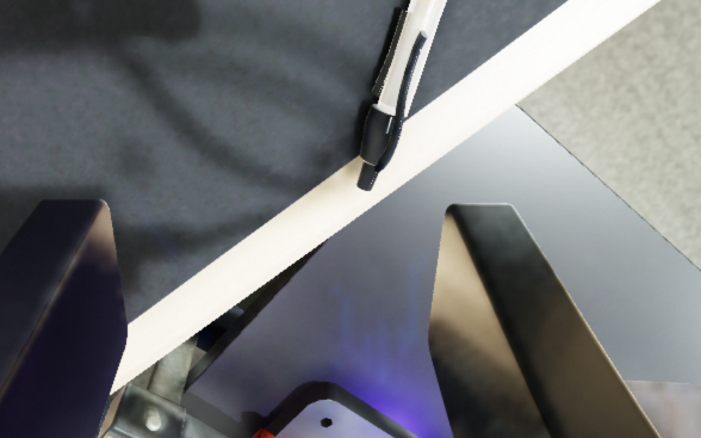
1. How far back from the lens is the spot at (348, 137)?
Approx. 21.2 centimeters
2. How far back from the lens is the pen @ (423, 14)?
Approx. 18.7 centimeters
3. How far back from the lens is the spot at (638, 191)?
Approx. 108.9 centimeters
